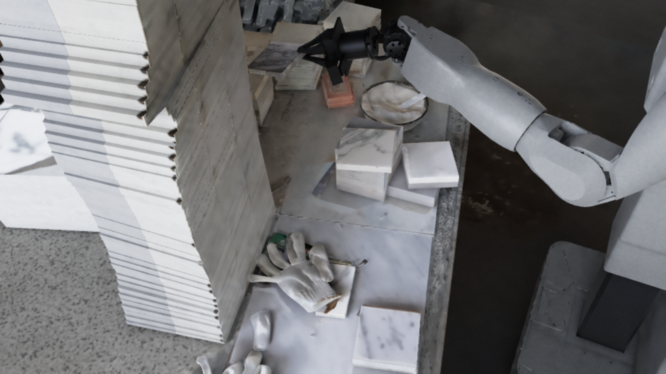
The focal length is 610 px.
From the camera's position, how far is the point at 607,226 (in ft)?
7.183

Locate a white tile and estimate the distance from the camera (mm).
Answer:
(439, 159), 1206 mm

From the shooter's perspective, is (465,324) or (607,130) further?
(607,130)

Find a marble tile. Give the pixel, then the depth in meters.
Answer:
(362,144), 1.140 meters

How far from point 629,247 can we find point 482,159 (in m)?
1.162

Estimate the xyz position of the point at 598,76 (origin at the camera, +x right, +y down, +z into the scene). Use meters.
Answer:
(1.211, -0.505, 2.780)

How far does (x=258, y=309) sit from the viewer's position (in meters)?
1.054

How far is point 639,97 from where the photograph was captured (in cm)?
267.1

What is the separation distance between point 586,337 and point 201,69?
131.0 cm

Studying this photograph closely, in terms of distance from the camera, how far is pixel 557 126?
3.551 feet

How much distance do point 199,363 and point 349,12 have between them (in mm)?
863

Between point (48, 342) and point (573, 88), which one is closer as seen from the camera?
point (48, 342)

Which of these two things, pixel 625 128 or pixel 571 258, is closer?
pixel 571 258

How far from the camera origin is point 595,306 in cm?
151.4

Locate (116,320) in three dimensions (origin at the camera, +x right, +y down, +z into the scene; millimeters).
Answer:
(-376, 232, 1060)

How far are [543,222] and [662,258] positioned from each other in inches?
36.58

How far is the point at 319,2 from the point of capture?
8.017 feet

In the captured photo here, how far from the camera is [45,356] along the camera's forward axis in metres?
1.016

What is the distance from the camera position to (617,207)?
2247 millimetres
